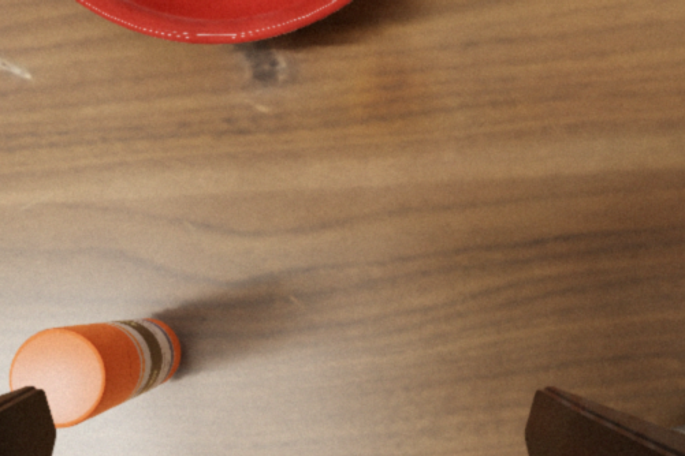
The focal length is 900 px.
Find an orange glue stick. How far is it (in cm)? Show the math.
Location: (160, 347)
Edge pixels: (129, 319), (150, 389)
Size in the image = √((150 − 129)² + (389 − 319)²) = 73 px
Real size ≈ 2.4 cm
Distance = focal length × real size ÷ size in the image = 900 × 2.4 ÷ 73 = 29.6 cm
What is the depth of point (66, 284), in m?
0.34
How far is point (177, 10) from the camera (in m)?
0.32
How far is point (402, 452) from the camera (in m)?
0.33
